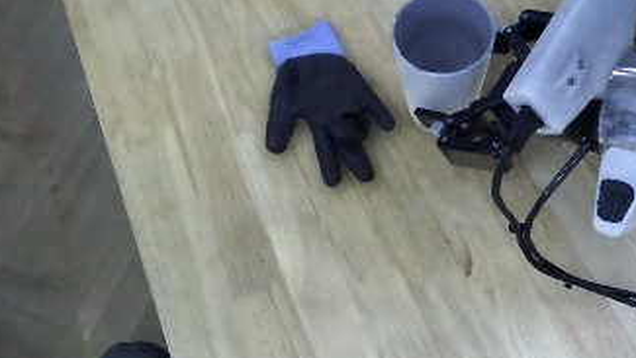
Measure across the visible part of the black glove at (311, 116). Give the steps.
Physical size ~ 12.2 cm
Edge pixels: (266, 148), (365, 79)
Size in the image = sqrt((365 - 266)**2 + (148 - 79)**2) = 121 px
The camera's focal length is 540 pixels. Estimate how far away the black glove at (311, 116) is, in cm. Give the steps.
Distance = focal length * physical size / size in the image = 540 * 12.2 / 121 = 54.4 cm
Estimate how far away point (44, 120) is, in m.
1.39
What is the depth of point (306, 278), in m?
0.51
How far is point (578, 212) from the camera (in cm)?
50.7
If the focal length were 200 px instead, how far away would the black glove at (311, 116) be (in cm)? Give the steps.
Distance = focal length * physical size / size in the image = 200 * 12.2 / 121 = 20.2 cm
